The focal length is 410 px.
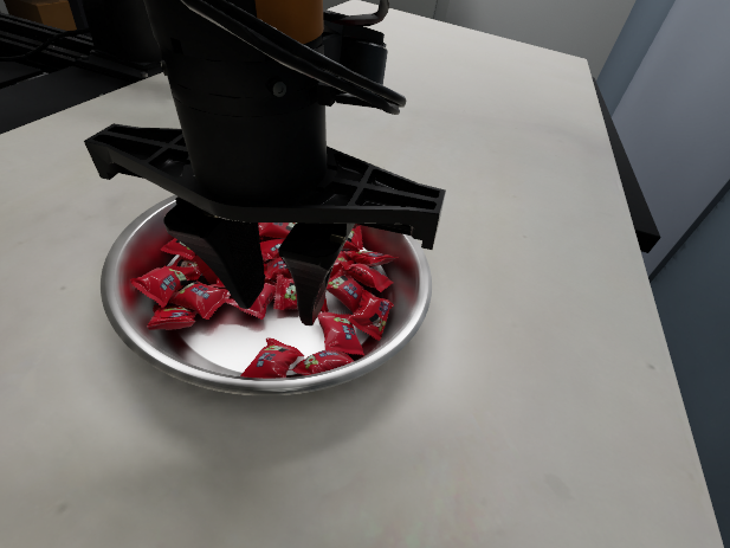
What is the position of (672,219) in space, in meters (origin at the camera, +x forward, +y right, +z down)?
(0.970, 0.740, -0.129)

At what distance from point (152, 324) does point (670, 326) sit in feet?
3.203

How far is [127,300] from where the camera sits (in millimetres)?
278

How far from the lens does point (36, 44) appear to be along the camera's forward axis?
0.671 m

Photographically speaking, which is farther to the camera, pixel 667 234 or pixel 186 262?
pixel 667 234

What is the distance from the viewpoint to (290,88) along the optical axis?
14.5 cm

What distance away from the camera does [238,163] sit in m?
0.157

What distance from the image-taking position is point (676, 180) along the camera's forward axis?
101.7cm

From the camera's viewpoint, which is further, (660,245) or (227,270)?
(660,245)

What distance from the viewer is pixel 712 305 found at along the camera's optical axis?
29.18 inches

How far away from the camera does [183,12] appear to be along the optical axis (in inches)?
4.93

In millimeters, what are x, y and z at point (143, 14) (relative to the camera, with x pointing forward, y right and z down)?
(606, -306, -357)

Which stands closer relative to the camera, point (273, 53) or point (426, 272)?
point (273, 53)

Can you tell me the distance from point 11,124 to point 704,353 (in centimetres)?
109.2

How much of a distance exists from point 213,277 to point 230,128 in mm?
203

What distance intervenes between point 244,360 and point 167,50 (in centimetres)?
19.9

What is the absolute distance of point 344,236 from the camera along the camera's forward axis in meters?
0.189
